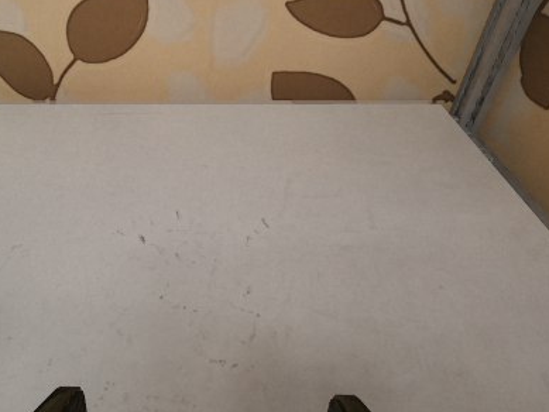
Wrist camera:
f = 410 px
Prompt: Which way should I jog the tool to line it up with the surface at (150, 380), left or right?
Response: Left.

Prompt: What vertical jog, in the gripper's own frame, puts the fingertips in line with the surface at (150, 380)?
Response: Down: 11.8 centimetres.

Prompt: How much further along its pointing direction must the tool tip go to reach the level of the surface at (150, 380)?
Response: 10.5 centimetres.

